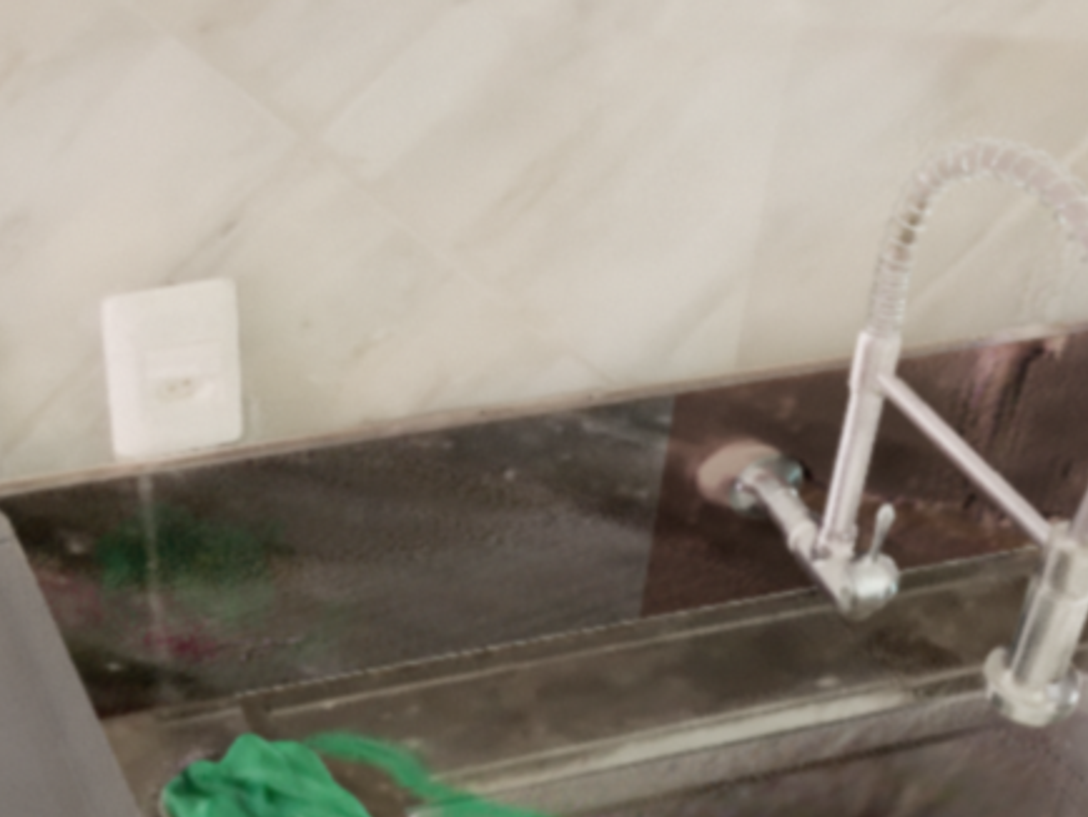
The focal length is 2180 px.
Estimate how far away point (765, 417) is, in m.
1.494
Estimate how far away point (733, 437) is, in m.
1.495
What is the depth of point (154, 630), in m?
1.427
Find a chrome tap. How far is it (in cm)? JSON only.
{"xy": [1061, 587], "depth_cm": 117.8}
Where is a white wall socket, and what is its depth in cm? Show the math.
Position in the image: (191, 379)
Edge pixels: (105, 375), (237, 363)
Span in the image = √((237 − 105)² + (375 − 363)²) = 133 px
Physical span ≈ 8.1 cm
Distance = focal length × physical span ÷ span in the image = 2180 × 8.1 ÷ 133 = 132.8 cm
